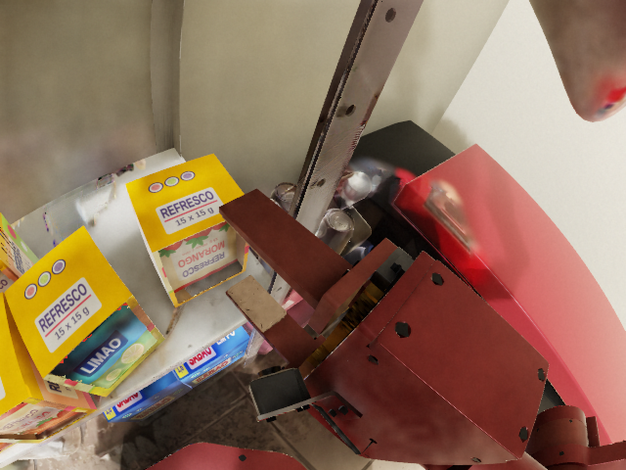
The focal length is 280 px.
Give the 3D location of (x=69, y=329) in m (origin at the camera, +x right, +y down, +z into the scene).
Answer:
(-0.160, 0.062, 0.126)

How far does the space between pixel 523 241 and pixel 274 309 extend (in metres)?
0.680

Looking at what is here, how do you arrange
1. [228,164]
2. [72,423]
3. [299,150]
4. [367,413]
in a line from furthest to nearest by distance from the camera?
[299,150], [228,164], [72,423], [367,413]

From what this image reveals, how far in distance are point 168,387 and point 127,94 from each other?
0.505 metres

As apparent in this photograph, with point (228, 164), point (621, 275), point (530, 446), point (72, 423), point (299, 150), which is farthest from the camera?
point (621, 275)

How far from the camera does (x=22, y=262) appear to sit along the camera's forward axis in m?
0.172

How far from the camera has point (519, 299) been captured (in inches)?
17.21

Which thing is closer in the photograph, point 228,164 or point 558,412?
point 558,412

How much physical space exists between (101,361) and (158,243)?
0.110 m

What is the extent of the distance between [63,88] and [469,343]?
42.4 cm

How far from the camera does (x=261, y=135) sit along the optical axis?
0.537 metres

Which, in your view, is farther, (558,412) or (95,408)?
(95,408)

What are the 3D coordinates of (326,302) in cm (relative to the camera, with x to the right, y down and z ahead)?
(0.4, 2.0, 8.3)

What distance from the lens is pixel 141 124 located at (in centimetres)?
32.9

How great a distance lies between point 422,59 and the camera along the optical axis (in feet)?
2.253

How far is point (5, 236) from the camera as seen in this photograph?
151 millimetres

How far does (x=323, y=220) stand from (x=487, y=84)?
44.15 inches

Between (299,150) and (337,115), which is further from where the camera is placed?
(299,150)

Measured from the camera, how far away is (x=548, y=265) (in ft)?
1.791

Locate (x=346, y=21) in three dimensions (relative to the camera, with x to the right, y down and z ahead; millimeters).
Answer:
(64, -408, 419)

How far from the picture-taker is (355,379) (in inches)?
3.55

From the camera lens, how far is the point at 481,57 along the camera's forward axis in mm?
921

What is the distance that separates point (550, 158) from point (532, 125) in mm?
165
